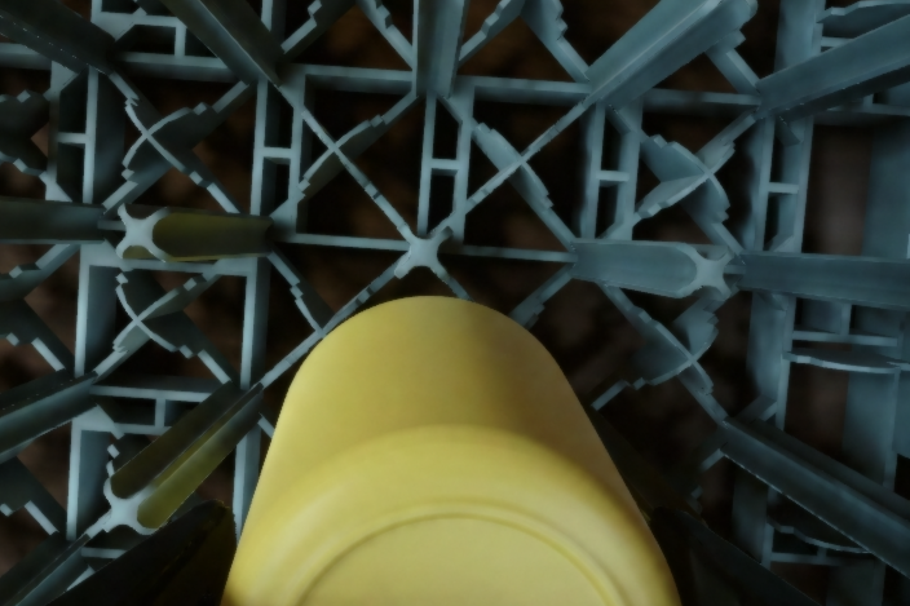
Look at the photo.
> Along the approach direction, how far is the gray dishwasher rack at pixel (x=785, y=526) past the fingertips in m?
0.076
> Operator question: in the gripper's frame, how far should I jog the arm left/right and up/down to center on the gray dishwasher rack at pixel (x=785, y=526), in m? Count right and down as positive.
+0.106, +0.065
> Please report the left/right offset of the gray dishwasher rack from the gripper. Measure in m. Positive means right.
+0.106
